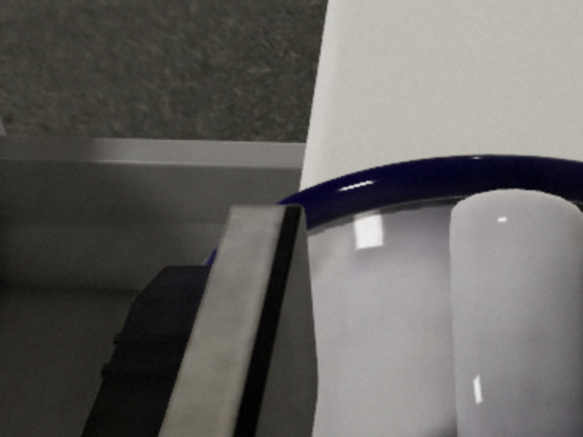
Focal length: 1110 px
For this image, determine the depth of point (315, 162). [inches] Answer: 10.6 inches
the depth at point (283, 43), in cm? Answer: 169.5 centimeters
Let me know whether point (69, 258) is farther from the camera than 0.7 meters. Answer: No
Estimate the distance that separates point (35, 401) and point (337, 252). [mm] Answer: 347 millimeters
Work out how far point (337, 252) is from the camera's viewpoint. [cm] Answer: 14.1 centimeters
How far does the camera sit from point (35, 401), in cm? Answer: 46.5 centimeters
